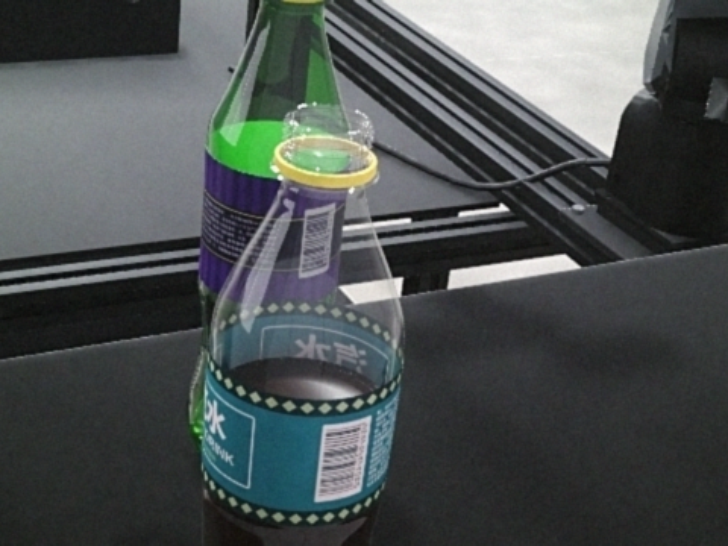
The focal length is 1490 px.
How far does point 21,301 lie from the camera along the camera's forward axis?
3.196 feet

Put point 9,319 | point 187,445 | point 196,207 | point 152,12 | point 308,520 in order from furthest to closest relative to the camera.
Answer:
point 152,12, point 196,207, point 9,319, point 187,445, point 308,520

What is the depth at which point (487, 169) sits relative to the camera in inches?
47.21

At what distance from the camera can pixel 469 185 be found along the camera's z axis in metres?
1.171

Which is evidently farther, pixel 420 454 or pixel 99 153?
pixel 99 153

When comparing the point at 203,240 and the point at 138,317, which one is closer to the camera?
the point at 203,240

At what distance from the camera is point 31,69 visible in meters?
1.311

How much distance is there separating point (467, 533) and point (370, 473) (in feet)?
0.673

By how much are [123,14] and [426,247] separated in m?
0.412

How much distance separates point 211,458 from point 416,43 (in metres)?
0.985

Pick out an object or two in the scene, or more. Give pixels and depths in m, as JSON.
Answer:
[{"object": "cola", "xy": [311, 446], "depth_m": 0.455}]

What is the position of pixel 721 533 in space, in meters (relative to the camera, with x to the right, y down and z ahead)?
(0.166, 0.121, 0.687)

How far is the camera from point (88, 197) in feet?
3.583

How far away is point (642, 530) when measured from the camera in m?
0.683

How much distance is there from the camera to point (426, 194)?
1163 mm

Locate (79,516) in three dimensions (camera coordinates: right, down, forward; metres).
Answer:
(-0.123, 0.106, 0.648)

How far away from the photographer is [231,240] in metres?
0.621

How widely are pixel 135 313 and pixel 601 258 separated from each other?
335 mm
